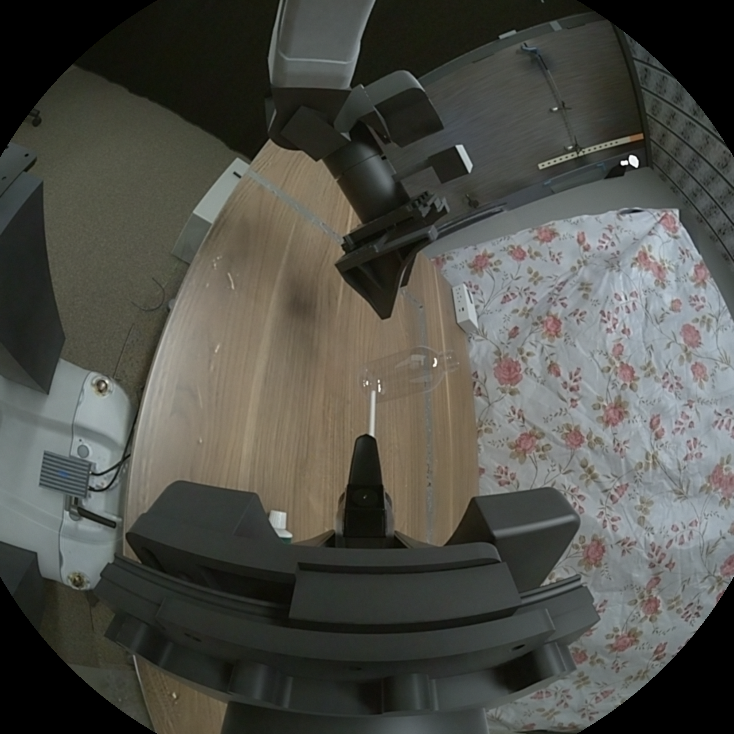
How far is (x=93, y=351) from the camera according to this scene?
69.1 centimetres

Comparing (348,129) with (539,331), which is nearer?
(348,129)

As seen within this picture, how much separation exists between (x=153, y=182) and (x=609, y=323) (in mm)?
1864

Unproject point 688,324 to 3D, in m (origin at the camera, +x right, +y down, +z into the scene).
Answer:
(0.825, -0.109, 0.408)

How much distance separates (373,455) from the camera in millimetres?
136

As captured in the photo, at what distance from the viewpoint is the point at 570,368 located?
0.618 metres

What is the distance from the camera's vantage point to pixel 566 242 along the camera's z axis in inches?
27.60

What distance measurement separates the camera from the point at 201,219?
0.854 metres

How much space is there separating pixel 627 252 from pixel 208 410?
102.5cm

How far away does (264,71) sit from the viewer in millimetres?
900

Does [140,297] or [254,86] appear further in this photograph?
[254,86]

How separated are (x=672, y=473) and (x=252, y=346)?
2.808 feet

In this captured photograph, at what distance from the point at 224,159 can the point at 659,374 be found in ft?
7.146

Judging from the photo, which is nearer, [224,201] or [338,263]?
[338,263]

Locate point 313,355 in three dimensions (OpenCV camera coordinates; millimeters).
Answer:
(-66, -14, 360)

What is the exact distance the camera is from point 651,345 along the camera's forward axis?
1.572 ft

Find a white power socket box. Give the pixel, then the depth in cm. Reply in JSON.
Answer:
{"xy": [461, 309], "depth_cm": 80.3}

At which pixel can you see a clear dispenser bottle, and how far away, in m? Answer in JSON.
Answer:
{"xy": [399, 383], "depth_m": 0.361}

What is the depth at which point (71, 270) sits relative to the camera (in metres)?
0.636
